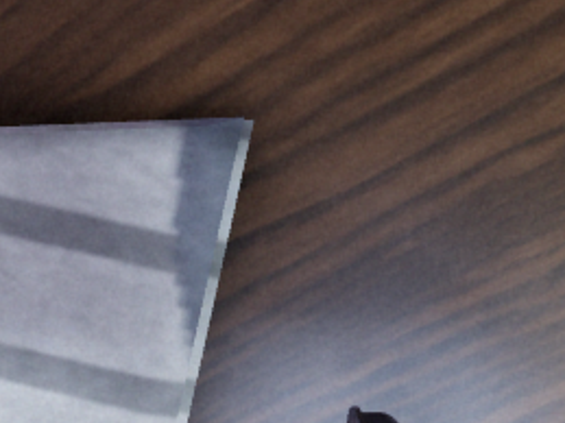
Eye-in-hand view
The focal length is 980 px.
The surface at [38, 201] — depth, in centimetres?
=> From the lens, the surface at [38, 201] is about 16.9 cm away.
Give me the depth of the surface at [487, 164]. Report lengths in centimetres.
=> From the viewpoint of this photo, the surface at [487, 164] is 17.7 cm away.
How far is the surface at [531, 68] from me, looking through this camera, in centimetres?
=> The z-distance from the camera to the surface at [531, 68] is 17.5 cm.
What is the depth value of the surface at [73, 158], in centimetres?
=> The surface at [73, 158] has a depth from the camera of 16.8 cm.
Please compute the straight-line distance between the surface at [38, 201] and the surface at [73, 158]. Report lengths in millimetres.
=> The direct distance between the surface at [38, 201] and the surface at [73, 158] works out to 10 mm.
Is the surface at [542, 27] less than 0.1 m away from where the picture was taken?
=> No.
